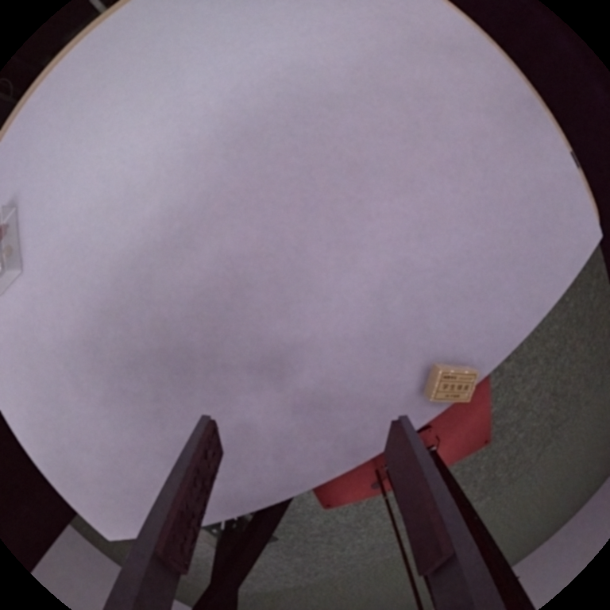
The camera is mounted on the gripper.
Q1. Report the depth value at point 311,475. Use cm. Digits only.
A1. 16

Q2. Report the depth value at the tan eraser at 449,384. Use cm. Digits only.
A2. 14

Q3. Report the depth value at point 228,144. Use cm. Digits only.
A3. 13

Q4. Report the depth value at point 115,295. Use cm. Digits only.
A4. 14

